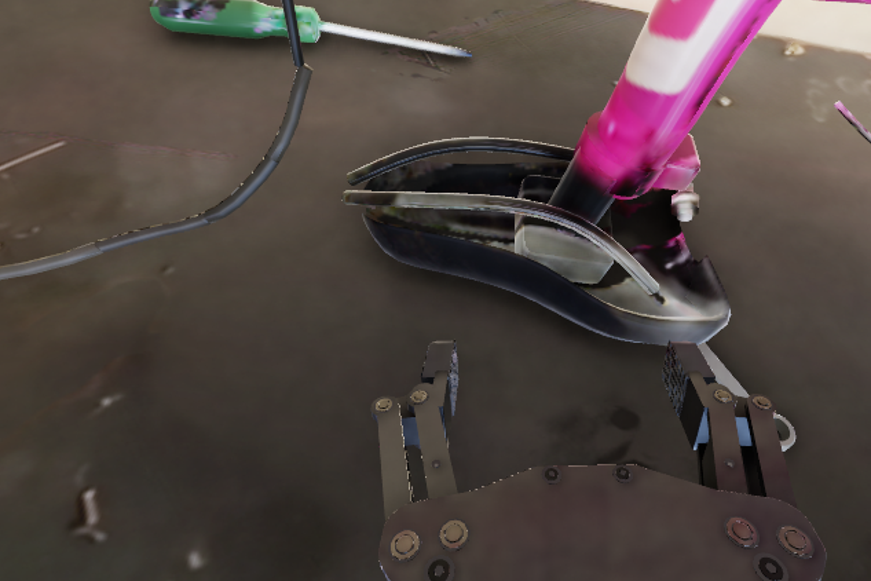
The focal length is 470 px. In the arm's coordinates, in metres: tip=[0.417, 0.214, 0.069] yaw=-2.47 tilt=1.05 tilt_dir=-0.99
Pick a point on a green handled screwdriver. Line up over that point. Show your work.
Green handled screwdriver: pixel (266, 21)
Where the gripper would land: (526, 394)
Error right in the picture: about -0.158 m
Error up in the picture: about 0.215 m
Picture right, in the arm's axes = (cos(yaw), sin(yaw)) = (cos(-2.47), sin(-2.47)) = (-0.783, -0.622)
Picture up, in the arm's axes = (-sin(yaw), cos(yaw)) = (0.622, -0.783)
Move = error right * picture right + error up * picture up = -0.158 * (-0.783, -0.622) + 0.215 * (0.622, -0.783) = (0.257, -0.070) m
New position = tip + move = (0.417, 0.214) + (0.257, -0.070) = (0.674, 0.144) m
Length of the move = sqrt(0.257^2 + (-0.070)^2) = 0.266 m
Lined up already (within 0.02 m)? 0.266 >= 0.02, so no
